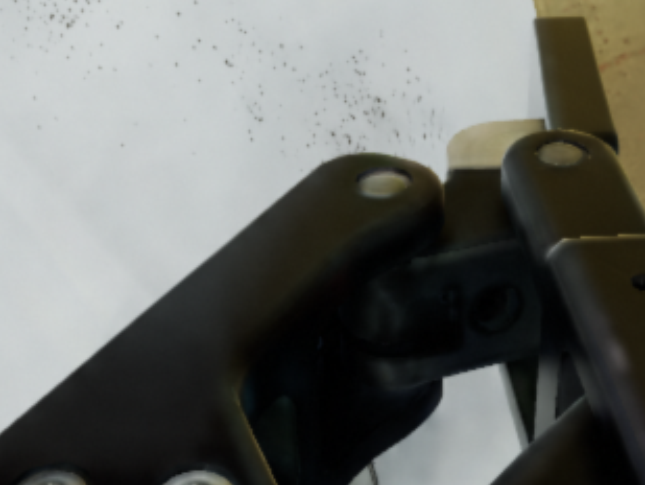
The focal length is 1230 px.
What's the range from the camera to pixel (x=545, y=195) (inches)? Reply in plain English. It's 4.6 inches away.
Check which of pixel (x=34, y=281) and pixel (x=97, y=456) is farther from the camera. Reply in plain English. I think pixel (x=34, y=281).
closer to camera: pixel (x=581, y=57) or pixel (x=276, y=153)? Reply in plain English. That's pixel (x=581, y=57).
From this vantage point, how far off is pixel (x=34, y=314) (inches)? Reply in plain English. Maybe 22.4 inches.
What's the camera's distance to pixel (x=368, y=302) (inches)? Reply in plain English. Close to 4.8 inches.
